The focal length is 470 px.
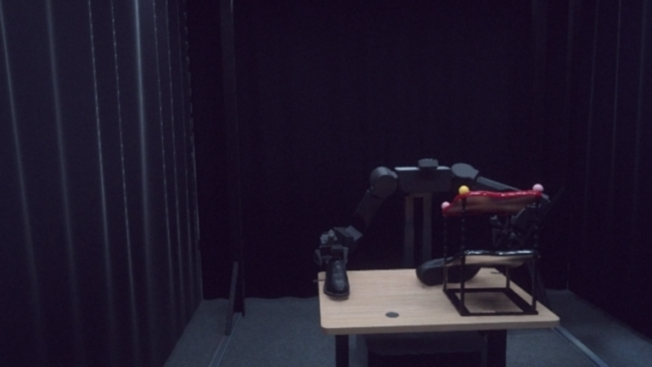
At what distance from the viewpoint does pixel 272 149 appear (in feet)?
11.368

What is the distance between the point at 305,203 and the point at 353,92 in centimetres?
90.4

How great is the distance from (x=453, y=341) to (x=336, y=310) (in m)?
0.985

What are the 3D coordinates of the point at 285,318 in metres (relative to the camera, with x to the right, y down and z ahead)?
(-0.287, 0.958, 3.324)

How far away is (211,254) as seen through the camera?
3.557 m

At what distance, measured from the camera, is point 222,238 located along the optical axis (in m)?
3.545

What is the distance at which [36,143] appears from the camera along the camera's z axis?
1.489m

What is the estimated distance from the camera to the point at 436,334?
2.449 metres

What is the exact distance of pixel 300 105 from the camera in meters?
3.395

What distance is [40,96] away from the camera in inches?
58.67

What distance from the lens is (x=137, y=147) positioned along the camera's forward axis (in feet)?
7.272

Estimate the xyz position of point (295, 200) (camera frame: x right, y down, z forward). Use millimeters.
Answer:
(-232, 130, 3495)

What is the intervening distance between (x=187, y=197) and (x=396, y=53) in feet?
5.925

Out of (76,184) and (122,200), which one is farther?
(122,200)

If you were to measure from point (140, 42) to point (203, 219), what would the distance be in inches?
58.54

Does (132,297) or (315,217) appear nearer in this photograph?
(132,297)

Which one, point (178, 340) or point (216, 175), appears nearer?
point (178, 340)

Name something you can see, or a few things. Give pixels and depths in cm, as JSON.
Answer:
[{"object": "black shoe", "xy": [337, 287], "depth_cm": 176.0}, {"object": "shoe rack", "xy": [521, 198], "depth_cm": 156.8}]
